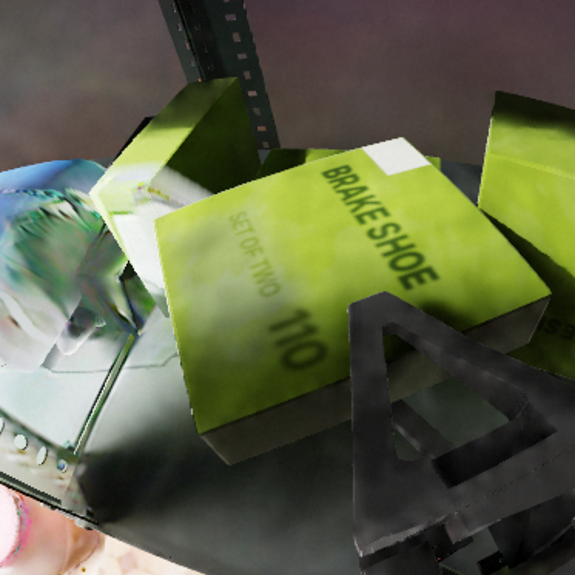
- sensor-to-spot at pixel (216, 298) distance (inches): 6.6
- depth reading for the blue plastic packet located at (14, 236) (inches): 9.4
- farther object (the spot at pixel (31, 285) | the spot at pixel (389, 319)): spot at pixel (31, 285)
